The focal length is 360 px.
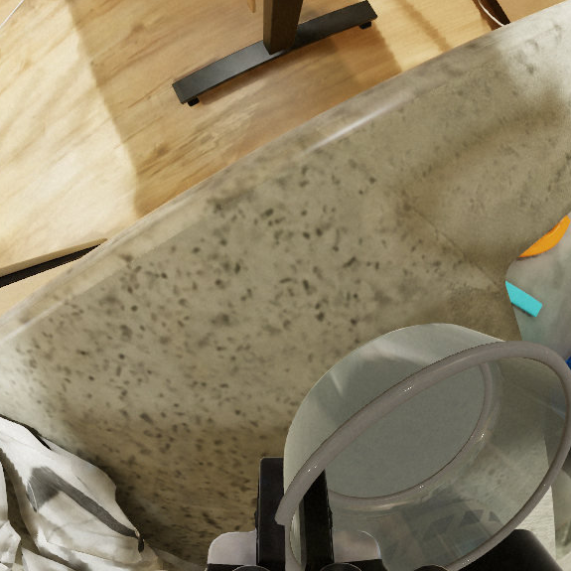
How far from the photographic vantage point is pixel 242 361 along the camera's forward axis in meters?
0.139

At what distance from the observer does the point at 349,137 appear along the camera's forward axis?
12.0 centimetres

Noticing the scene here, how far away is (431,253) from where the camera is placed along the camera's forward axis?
0.437 ft

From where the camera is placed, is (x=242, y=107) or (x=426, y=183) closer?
(x=426, y=183)

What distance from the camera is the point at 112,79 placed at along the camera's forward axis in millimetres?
858

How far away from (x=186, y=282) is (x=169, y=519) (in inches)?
5.39

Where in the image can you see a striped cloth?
[97,534]

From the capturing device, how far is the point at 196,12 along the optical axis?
0.821 metres

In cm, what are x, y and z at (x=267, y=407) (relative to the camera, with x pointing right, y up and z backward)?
(-0.7, -5.1, -14.5)

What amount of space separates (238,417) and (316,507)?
0.066 m

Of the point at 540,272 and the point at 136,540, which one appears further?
the point at 540,272

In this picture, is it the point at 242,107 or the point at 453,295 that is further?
the point at 242,107

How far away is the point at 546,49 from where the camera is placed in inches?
4.46

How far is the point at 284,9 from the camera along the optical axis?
0.569 metres

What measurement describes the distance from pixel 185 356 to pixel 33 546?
23.1 centimetres

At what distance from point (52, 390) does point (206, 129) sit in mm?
924

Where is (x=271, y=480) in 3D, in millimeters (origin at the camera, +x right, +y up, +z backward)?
(-4, -57, -95)

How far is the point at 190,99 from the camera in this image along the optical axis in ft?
2.765
